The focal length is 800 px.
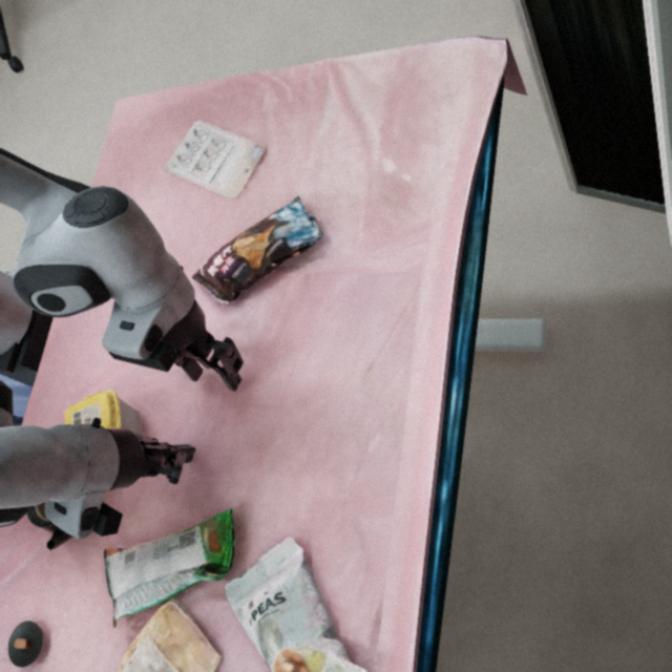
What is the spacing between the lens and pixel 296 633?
0.93m

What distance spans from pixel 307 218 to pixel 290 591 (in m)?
0.52

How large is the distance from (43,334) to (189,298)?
500mm

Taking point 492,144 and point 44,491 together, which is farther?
point 492,144

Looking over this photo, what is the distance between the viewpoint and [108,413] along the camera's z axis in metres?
1.11

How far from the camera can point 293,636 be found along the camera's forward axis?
3.057ft

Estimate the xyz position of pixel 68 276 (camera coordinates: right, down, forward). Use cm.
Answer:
(-29.9, -6.6, 89.5)

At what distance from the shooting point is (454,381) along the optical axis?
1001 mm

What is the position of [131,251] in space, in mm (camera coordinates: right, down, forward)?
(-227, -94, 890)

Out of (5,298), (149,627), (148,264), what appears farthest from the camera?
(5,298)

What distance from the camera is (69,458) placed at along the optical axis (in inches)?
34.63

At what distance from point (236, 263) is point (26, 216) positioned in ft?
0.97

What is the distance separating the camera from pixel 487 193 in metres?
1.08

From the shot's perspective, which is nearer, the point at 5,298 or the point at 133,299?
the point at 133,299

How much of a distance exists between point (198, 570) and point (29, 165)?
21.35 inches

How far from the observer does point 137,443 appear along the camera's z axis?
97.8cm

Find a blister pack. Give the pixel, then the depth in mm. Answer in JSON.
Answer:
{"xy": [211, 149], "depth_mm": 1300}

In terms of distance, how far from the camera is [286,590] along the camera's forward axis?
38.06 inches
